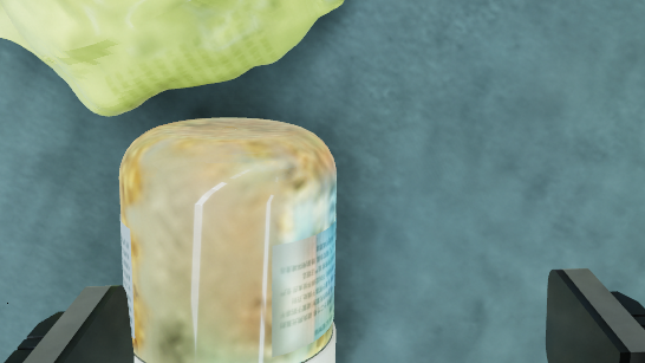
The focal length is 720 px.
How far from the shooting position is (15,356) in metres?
0.125

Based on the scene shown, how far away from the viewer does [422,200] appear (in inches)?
10.19

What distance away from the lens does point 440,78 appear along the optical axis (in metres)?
0.248

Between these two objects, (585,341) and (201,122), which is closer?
(585,341)

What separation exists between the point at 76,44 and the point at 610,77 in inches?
6.80

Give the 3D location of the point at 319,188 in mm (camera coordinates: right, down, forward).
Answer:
(-1, 2, 206)

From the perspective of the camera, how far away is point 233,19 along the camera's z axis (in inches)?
7.75

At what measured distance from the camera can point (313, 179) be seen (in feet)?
0.668

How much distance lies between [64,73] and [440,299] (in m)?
0.152

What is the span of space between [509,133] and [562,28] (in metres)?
0.039

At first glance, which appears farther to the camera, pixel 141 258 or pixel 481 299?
pixel 481 299

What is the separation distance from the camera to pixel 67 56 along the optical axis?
199 mm

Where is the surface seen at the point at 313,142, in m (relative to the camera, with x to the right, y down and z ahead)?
(-0.003, -0.012, 0.214)

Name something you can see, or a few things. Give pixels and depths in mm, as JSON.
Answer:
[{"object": "white-lidded jar", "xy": [256, 260], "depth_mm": 197}]

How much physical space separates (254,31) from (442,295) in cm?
12.5

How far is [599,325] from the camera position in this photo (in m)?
0.117

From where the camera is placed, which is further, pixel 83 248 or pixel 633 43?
pixel 83 248

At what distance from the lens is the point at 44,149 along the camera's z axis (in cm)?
25.6
